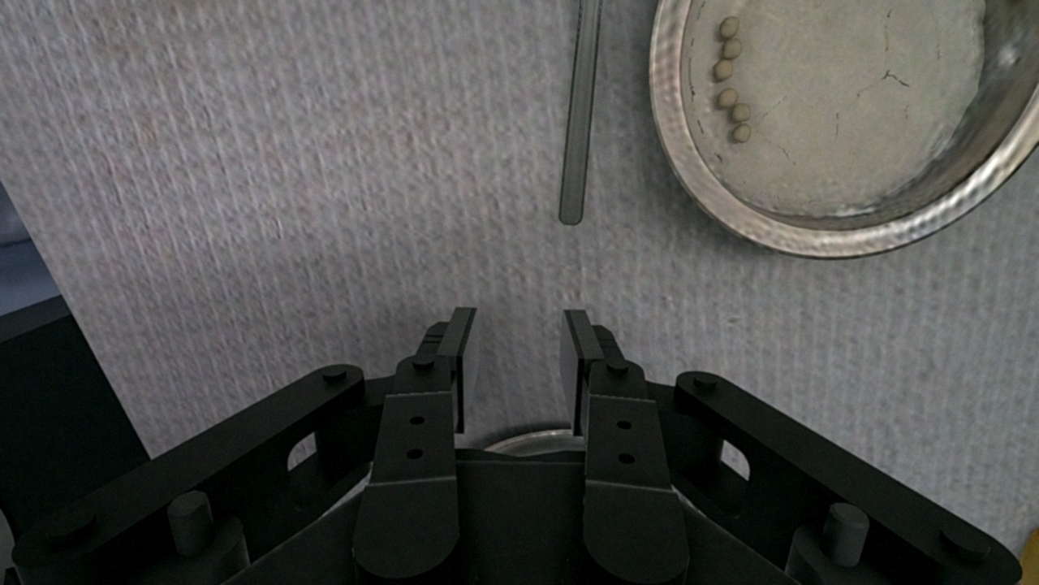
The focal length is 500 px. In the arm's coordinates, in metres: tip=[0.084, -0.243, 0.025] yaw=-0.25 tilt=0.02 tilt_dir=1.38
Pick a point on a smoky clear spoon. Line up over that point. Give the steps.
Smoky clear spoon: pixel (580, 120)
Going straight down, the gripper lands at: (519, 281)
Gap right in the picture: about 0.022 m
Gap up in the picture: about 0.067 m
Picture right, in the arm's axes = (cos(yaw), sin(yaw)) = (cos(-0.25), sin(-0.25)) = (0.969, -0.247)
Picture up, in the arm's axes = (-sin(yaw), cos(yaw)) = (0.247, 0.969)
Move = gap right * picture right + gap up * picture up = 0.022 * (0.969, -0.247) + 0.067 * (0.247, 0.969) = (0.038, 0.059) m
Target = tip + move = (0.084, -0.243) + (0.038, 0.059) = (0.122, -0.184) m
Length of the move = sqrt(0.038^2 + 0.059^2) = 0.070 m
Lined up before the move (within 0.02 m)? 0.070 >= 0.02, so no
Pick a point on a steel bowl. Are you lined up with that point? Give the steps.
Steel bowl: pixel (1002, 110)
Going straight down, the gripper lands at: (519, 281)
Gap right in the picture: about 0.158 m
Gap up in the picture: about 0.071 m
Picture right, in the arm's axes = (cos(yaw), sin(yaw)) = (cos(-0.25), sin(-0.25)) = (0.969, -0.247)
Picture up, in the arm's axes = (-sin(yaw), cos(yaw)) = (0.247, 0.969)
Move = gap right * picture right + gap up * picture up = 0.158 * (0.969, -0.247) + 0.071 * (0.247, 0.969) = (0.171, 0.030) m
Target = tip + move = (0.084, -0.243) + (0.171, 0.030) = (0.255, -0.213) m
Length of the move = sqrt(0.171^2 + 0.030^2) = 0.174 m
Lined up (within 0.02 m)? 0.174 >= 0.02, so no
